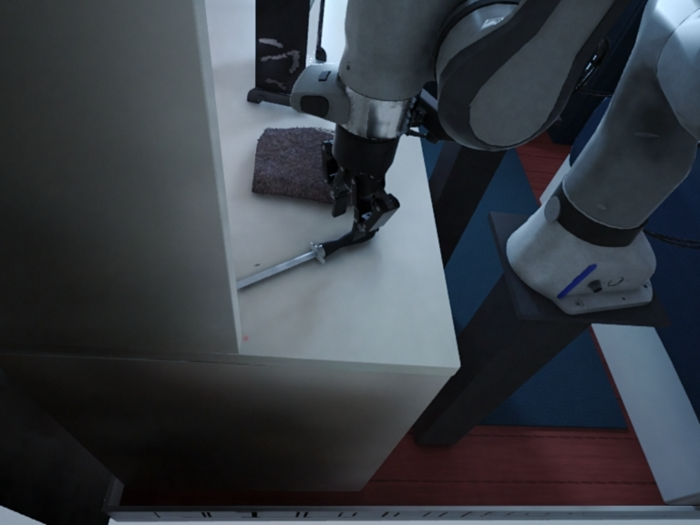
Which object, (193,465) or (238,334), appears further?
(193,465)

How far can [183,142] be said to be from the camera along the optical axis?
0.964 ft

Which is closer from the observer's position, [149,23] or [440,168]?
[149,23]

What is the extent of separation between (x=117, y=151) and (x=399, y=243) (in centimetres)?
45.7

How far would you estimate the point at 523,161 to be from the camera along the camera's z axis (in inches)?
85.99

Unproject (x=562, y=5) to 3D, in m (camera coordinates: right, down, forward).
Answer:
(0.141, -0.170, 0.295)

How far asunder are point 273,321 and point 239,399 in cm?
15.7

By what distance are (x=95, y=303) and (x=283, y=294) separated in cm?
22.6

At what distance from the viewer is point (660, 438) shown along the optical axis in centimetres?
128.7

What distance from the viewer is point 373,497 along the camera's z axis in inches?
45.51

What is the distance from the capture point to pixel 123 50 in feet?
0.804

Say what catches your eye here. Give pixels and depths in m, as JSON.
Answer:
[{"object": "sharpening steel", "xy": [323, 247], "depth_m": 0.635}]

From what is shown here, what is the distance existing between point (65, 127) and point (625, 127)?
53.8 centimetres

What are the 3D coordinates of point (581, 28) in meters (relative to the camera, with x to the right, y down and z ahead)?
(0.158, -0.160, 0.304)

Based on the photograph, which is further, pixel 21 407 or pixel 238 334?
pixel 21 407

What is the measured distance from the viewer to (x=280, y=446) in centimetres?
83.0

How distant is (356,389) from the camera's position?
2.062 ft

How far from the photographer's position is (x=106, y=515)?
1.015 meters
